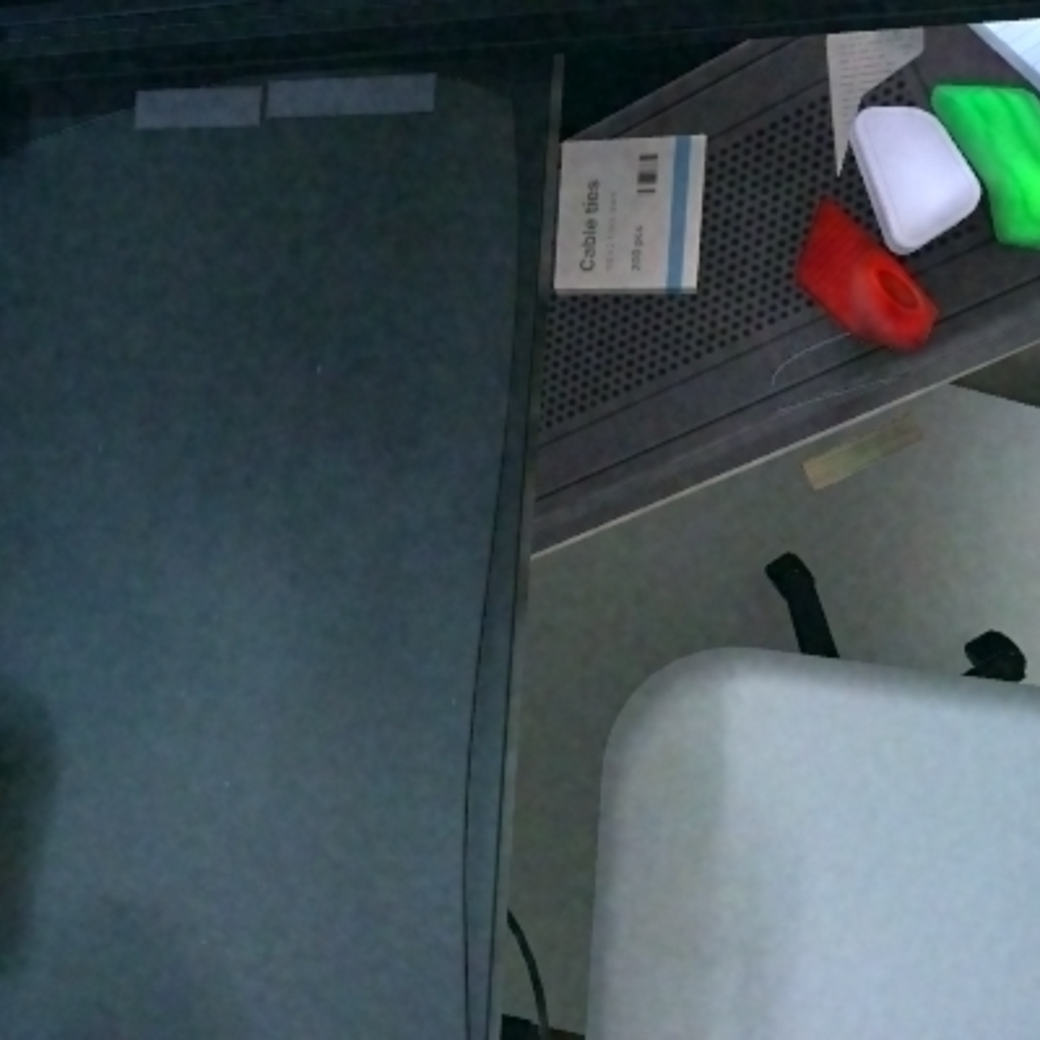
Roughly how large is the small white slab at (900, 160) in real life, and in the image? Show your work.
Physical span ≈ 7.2 cm
Endpoints: (868, 109), (944, 230)
Span in the image = √((944 - 868)² + (230 - 109)²) = 143 px
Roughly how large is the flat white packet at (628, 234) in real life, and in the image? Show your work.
Physical span ≈ 8.4 cm
Endpoints: (625, 293), (634, 138)
Span in the image = √((634 - 625)² + (293 - 138)²) = 155 px
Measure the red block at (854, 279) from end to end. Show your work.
Physical span ≈ 8.0 cm
Endpoints: (808, 236), (922, 343)
Span in the image = √((922 - 808)² + (343 - 236)²) = 156 px
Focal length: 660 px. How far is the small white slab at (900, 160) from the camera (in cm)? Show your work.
Distance from the camera = focal length × physical span / span in the image = 660 × 7.2 / 143 = 33.2 cm
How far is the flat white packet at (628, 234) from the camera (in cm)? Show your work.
Distance from the camera = focal length × physical span / span in the image = 660 × 8.4 / 155 = 35.8 cm
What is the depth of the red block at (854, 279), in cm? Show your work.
Distance from the camera = focal length × physical span / span in the image = 660 × 8.0 / 156 = 33.8 cm
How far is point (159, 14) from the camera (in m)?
0.241
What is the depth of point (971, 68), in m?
0.334
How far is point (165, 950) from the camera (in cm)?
26.3
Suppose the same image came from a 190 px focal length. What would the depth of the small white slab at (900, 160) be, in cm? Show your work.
Distance from the camera = focal length × physical span / span in the image = 190 × 7.2 / 143 = 9.6 cm
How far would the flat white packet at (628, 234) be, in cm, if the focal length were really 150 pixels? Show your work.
Distance from the camera = focal length × physical span / span in the image = 150 × 8.4 / 155 = 8.1 cm
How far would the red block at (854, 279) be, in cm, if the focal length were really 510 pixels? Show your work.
Distance from the camera = focal length × physical span / span in the image = 510 × 8.0 / 156 = 26.2 cm
